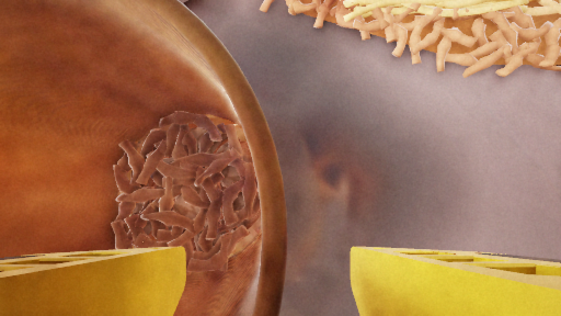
Looking at this photo, what's the depth of point x=124, y=85?
196 millimeters

Let me know the depth of the reddish-brown strips at pixel x=151, y=166.
241 millimeters

Tell me how far into the scene point x=263, y=147 sits, measured from the camera.
79 millimeters

Does point x=248, y=108 appear closer to the camera than point x=171, y=71 in this picture? Answer yes or no.
Yes

